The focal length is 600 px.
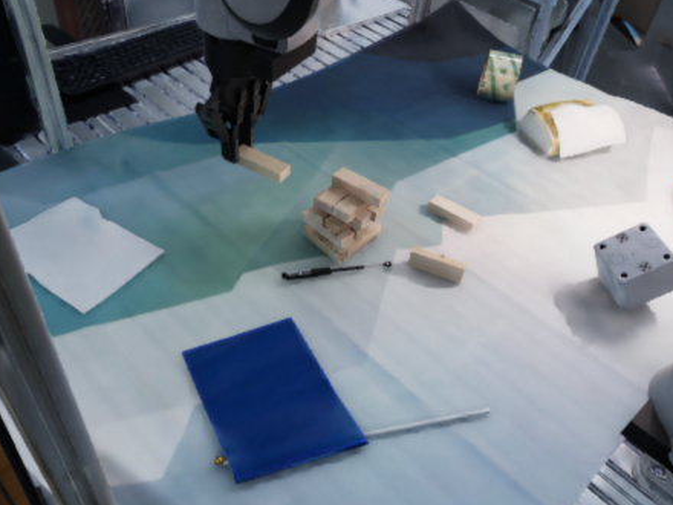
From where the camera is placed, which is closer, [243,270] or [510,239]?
[243,270]

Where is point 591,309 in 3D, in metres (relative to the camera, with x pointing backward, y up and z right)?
(-0.807, -0.078, 0.338)

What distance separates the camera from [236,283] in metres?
0.772

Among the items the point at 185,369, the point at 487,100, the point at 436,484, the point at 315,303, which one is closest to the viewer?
the point at 436,484

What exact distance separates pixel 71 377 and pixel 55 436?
333mm

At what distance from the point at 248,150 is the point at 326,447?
0.396 meters

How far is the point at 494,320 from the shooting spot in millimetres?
774

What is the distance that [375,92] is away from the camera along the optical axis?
117.7cm

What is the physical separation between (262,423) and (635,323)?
509 millimetres

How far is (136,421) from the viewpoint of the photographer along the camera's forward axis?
0.611m

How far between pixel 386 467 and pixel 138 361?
11.73 inches

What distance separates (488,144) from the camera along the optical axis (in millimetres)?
1083

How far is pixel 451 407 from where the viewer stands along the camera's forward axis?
26.30 inches

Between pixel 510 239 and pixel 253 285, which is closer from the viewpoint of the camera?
pixel 253 285

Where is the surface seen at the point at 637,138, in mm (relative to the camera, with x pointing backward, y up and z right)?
(-1140, 206, 549)

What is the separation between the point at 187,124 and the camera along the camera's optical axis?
1.029 metres

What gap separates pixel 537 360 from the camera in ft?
2.404
